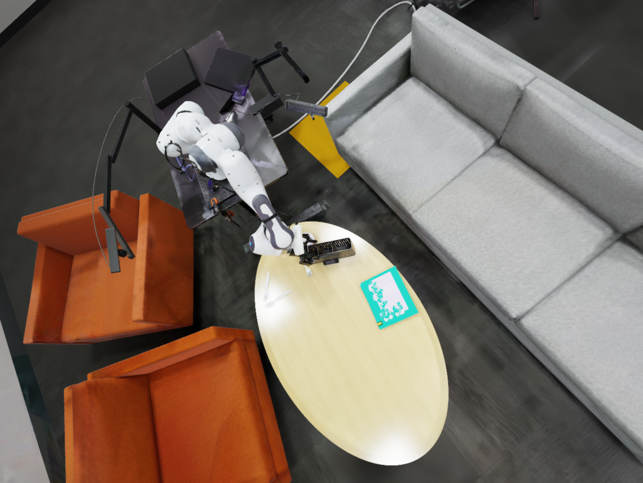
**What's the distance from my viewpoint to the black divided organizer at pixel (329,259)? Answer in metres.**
1.69

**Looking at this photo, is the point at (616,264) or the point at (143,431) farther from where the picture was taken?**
point at (143,431)

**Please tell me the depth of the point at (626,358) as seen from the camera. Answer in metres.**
1.36

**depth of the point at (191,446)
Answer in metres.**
1.73

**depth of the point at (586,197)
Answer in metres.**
1.51

